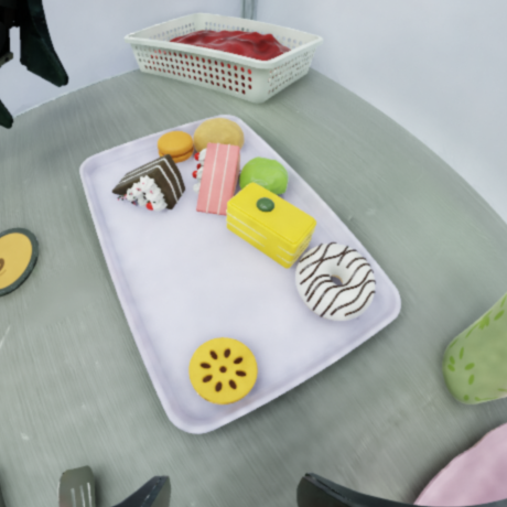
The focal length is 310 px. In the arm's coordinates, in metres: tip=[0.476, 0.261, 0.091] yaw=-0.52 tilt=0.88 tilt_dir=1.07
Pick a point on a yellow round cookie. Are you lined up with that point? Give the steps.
Yellow round cookie: at (219, 370)
Going straight down, the gripper lands at: (227, 459)
Offset right in the picture ~ -0.004 m
Offset up in the picture ~ 0.061 m
Picture right, in the arm's axes = (cos(yaw), sin(yaw)) = (cos(-0.52), sin(-0.52)) = (0.868, -0.497)
Picture up, in the arm's axes = (-sin(yaw), cos(yaw)) = (0.497, 0.868)
Move = offset right * picture right + offset up * picture up = -0.004 * (0.868, -0.497) + 0.061 * (0.497, 0.868) = (0.027, 0.055) m
Target = tip + move = (0.476, 0.261) + (0.027, 0.055) = (0.503, 0.316) m
Distance to move = sqrt(0.027**2 + 0.055**2) = 0.061 m
Lined up (within 0.02 m)? 0.061 >= 0.02, so no
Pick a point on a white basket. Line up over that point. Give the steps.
White basket: at (258, 66)
Going straight down, the gripper lands at: (227, 459)
Offset right in the picture ~ 0.055 m
Offset up in the picture ~ 0.413 m
Picture right, in the arm's axes = (cos(yaw), sin(yaw)) = (cos(-0.52), sin(-0.52)) = (0.868, -0.497)
Picture up, in the arm's axes = (-sin(yaw), cos(yaw)) = (0.497, 0.868)
Move = offset right * picture right + offset up * picture up = 0.055 * (0.868, -0.497) + 0.413 * (0.497, 0.868) = (0.253, 0.331) m
Target = tip + move = (0.476, 0.261) + (0.253, 0.331) = (0.729, 0.592) m
Distance to move = sqrt(0.253**2 + 0.331**2) = 0.417 m
Lined up already (within 0.02 m)? 0.417 >= 0.02, so no
